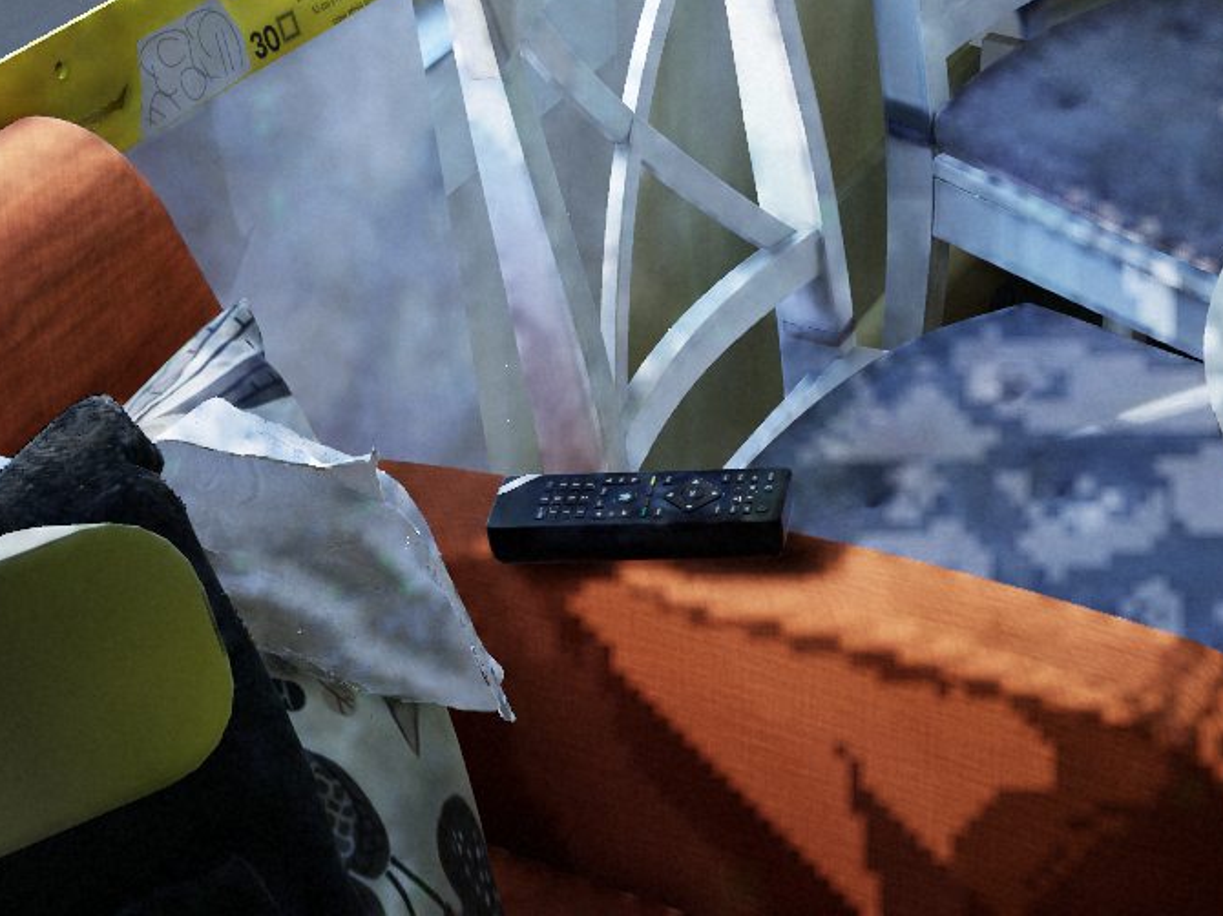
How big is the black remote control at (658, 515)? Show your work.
Physical size: about 16.5 cm
Edges: (487, 519), (791, 512)
Size in pixels = sqrt((791 - 487)^2 + (519 - 512)^2) = 304 px
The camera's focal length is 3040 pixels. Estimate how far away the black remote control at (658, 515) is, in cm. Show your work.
Distance from the camera = focal length * physical size / size in pixels = 3040 * 16.5 / 304 = 165.0 cm
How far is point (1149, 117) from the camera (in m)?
2.413
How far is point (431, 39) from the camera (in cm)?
212.7
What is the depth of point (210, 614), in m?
0.337
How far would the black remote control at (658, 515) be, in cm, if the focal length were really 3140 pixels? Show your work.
Distance from the camera = focal length * physical size / size in pixels = 3140 * 16.5 / 304 = 170.4 cm
